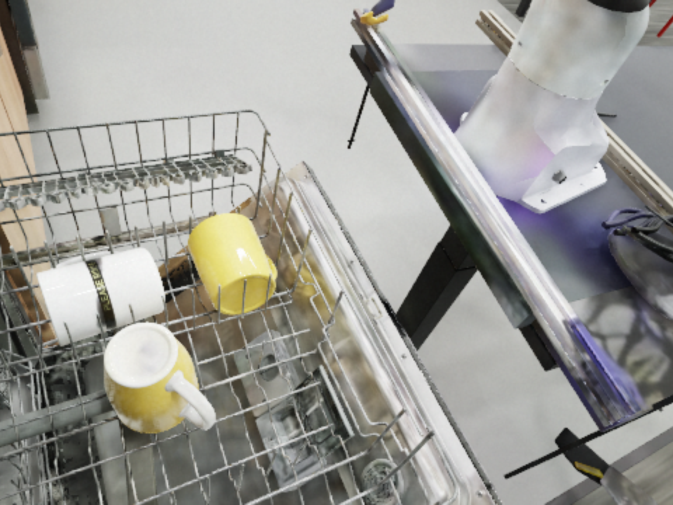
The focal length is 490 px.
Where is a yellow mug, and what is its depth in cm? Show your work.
Position in the image: (233, 250)
Edge pixels: (210, 217), (255, 308)
Size in the image = sqrt((255 - 210)^2 + (308 - 217)^2) = 102 px
Physical size: about 12.6 cm
Depth = focal length * physical size / size in the image = 490 * 12.6 / 102 = 60.5 cm
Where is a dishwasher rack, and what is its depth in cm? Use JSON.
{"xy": [86, 407], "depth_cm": 54.9}
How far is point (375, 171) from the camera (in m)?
1.791
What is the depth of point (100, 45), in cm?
188.5
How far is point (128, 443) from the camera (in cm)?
57.4
